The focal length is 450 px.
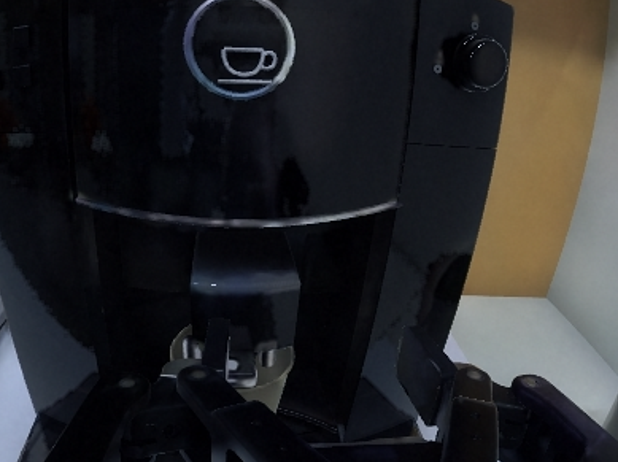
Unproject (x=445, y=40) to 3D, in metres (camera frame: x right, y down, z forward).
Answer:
(0.063, -0.086, 0.185)

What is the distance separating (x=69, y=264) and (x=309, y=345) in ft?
0.607

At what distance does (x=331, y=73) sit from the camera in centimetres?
16.5

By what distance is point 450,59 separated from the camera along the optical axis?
19.0cm

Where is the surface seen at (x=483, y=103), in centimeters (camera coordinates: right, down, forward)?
(8.9, -6.5, 21.1)

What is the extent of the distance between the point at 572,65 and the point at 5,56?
2.844ft

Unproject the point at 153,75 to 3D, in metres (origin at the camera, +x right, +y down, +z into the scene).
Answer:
(-0.056, -0.059, 0.153)

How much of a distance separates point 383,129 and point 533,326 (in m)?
0.748

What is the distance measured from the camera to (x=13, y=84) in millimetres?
163

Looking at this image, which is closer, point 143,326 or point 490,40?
point 490,40

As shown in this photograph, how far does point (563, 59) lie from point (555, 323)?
1.642 feet

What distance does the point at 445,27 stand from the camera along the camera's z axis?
18.3cm

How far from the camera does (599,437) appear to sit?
0.092m

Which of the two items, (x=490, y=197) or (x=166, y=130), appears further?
(x=490, y=197)

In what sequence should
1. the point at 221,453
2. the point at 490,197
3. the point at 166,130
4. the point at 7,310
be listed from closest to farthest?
the point at 221,453, the point at 166,130, the point at 7,310, the point at 490,197

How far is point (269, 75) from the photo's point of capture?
0.157 meters

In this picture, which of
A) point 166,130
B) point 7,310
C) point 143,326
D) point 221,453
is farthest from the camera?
point 143,326

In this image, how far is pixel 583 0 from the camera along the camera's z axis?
0.660 meters

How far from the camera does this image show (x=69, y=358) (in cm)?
22.0

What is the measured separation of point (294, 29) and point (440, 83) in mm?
76

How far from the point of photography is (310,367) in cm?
32.9

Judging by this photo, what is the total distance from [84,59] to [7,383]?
1.059 feet
